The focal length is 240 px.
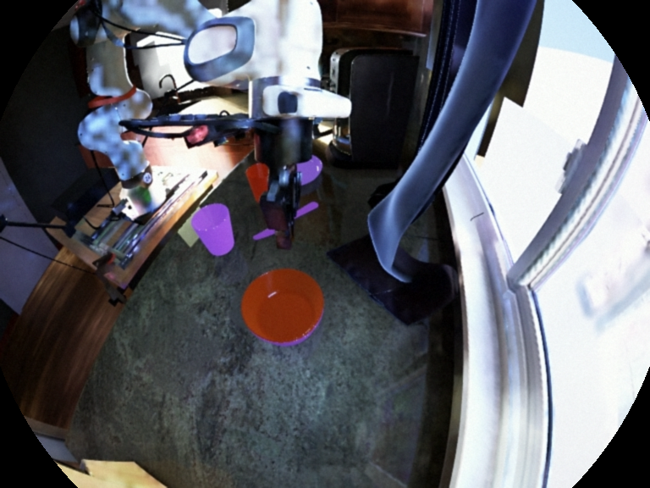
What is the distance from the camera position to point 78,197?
0.677m

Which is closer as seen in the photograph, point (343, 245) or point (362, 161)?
point (343, 245)

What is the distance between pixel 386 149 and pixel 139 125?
62.1 centimetres

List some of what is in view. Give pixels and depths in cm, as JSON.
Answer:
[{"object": "purple cup", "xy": [206, 219], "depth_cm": 44.6}, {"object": "countertop appliance", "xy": [393, 89], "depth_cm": 50.6}, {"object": "orange bowl", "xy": [297, 307], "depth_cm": 37.2}, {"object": "blue curtain", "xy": [476, 55], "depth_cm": 15.3}]

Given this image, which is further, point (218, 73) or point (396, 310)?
point (396, 310)

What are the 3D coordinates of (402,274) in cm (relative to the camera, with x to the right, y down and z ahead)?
(14.0, 5.6, 41.4)

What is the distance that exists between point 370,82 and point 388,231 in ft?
1.326

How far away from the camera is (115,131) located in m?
0.434

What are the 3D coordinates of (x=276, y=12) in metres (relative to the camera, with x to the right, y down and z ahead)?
(-0.052, -0.248, 0.167)

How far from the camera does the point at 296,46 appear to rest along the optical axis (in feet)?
0.633

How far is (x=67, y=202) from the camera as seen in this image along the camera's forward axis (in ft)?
2.178

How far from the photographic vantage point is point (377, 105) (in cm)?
54.0

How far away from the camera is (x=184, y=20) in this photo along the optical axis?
0.225 m

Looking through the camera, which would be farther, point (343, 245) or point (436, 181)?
point (343, 245)

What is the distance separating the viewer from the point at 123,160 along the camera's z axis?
19.72 inches

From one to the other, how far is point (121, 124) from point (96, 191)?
112.5 cm

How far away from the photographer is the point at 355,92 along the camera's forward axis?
0.512 metres

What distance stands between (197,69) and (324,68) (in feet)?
4.237
